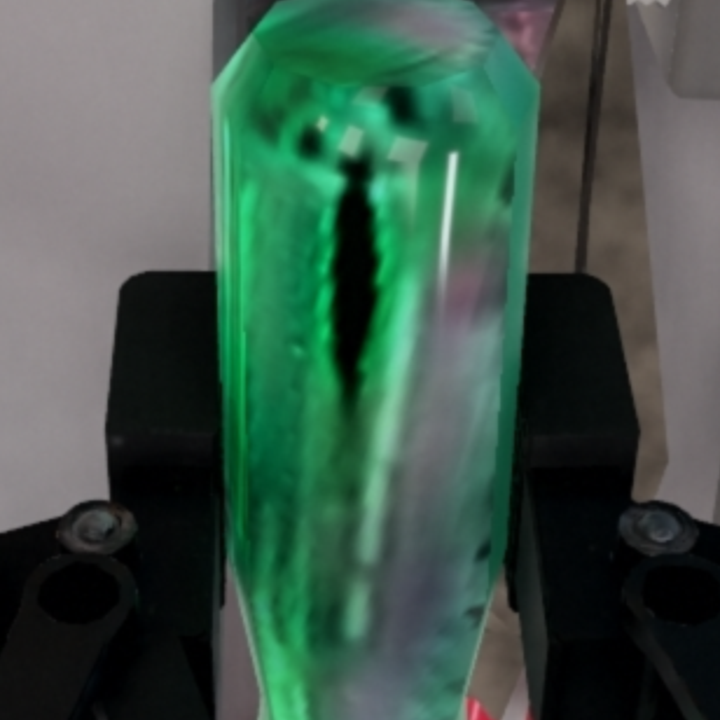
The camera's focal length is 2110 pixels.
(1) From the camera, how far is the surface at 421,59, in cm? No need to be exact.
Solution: 13 cm
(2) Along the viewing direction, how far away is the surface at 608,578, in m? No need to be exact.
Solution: 0.14 m
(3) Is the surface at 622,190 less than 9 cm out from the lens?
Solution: nope
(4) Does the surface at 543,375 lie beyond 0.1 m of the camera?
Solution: yep
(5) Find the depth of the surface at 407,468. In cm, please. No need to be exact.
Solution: 14 cm
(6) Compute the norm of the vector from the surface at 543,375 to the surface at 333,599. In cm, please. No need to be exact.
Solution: 2 cm
